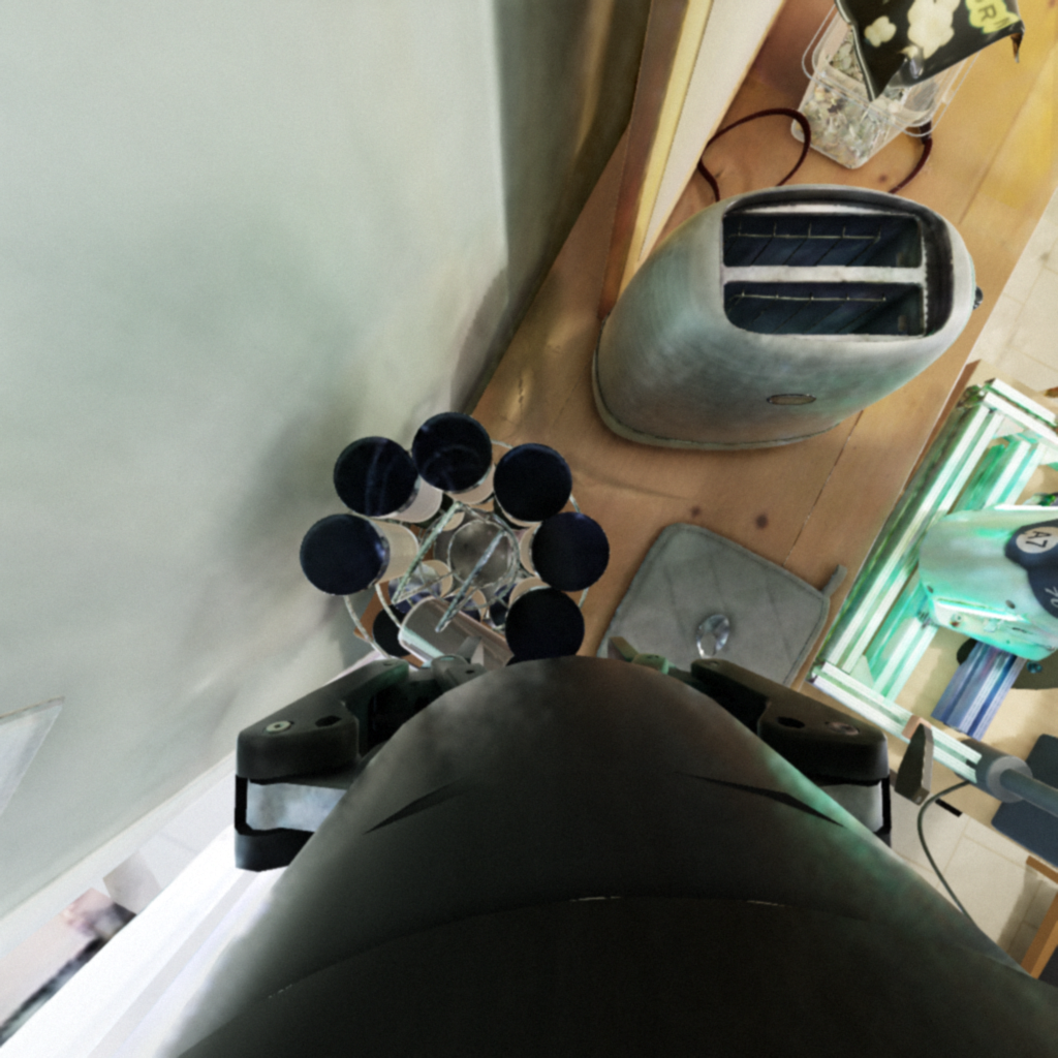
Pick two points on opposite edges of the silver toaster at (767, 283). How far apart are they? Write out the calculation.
True size ≈ 23.0 cm
Edges: (739, 194), (817, 435)
Size in pixels = √((817 − 739)² + (435 − 194)²) = 253 px
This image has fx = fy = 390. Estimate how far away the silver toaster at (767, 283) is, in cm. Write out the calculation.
Distance = focal length × true size ÷ size in pixels = 390 × 23.0 ÷ 253 = 35.5 cm
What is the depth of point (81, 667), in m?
0.178
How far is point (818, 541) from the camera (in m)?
0.449
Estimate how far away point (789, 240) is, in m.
0.309
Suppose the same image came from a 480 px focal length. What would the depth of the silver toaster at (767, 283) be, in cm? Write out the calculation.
Distance = focal length × true size ÷ size in pixels = 480 × 23.0 ÷ 253 = 43.6 cm
